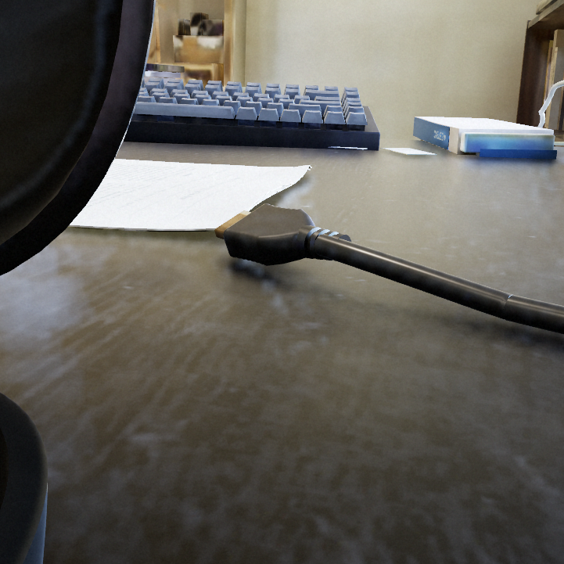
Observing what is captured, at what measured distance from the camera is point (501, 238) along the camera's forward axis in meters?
0.278

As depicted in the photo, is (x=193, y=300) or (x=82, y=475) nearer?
(x=82, y=475)

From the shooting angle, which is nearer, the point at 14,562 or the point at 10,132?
the point at 14,562

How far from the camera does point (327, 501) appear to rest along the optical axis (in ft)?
0.323

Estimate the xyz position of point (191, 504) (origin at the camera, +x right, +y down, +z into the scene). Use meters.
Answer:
(-0.012, 0.029, 0.097)

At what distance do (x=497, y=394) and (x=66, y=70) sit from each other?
0.091 meters

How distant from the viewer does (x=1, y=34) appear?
3.50 inches

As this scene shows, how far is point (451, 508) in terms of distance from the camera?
0.098 metres

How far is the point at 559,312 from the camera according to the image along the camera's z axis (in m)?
0.166

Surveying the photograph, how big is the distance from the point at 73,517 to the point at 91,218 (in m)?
0.197

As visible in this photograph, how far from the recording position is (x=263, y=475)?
0.343 feet

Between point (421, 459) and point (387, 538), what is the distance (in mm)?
22

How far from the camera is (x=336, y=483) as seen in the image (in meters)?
0.103

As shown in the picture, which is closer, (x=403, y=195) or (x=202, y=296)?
(x=202, y=296)

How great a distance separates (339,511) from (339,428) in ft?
0.080

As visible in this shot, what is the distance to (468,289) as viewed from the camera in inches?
7.03

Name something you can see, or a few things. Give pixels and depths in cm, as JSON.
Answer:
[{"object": "black cable", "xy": [256, 242], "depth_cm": 21.6}, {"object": "flat box", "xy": [510, 145], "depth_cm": 60.4}]

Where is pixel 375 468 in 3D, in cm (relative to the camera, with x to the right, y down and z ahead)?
(1.4, 2.7, 10.8)
